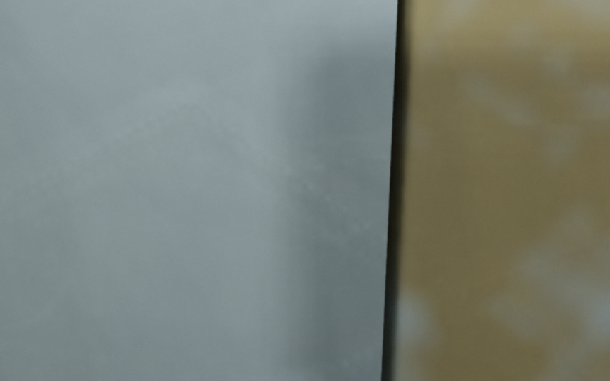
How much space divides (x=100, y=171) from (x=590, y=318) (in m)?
0.039

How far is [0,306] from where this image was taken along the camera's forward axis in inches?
2.67

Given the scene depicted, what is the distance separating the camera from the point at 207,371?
0.070 meters

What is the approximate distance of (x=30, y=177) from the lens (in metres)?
0.064

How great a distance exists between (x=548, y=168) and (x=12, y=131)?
38 millimetres

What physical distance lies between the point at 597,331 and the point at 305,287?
2.3cm

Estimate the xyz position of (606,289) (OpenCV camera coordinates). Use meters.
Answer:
(0.023, 0.007, 0.071)

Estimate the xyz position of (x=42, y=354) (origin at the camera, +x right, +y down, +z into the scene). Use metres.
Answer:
(-0.020, 0.013, 0.069)

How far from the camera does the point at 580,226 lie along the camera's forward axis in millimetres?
69

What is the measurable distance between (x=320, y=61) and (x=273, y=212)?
0.037ft

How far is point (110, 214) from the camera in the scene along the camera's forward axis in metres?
0.065

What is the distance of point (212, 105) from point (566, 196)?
2.6 centimetres

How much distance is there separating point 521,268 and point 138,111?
0.101 feet

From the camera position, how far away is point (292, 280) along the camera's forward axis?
0.067 metres

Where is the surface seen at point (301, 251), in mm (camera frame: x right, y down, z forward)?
(0, 4, 66)

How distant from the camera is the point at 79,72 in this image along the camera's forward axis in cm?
6.1

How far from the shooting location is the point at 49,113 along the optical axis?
62 mm

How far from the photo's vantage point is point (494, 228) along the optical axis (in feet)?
0.225
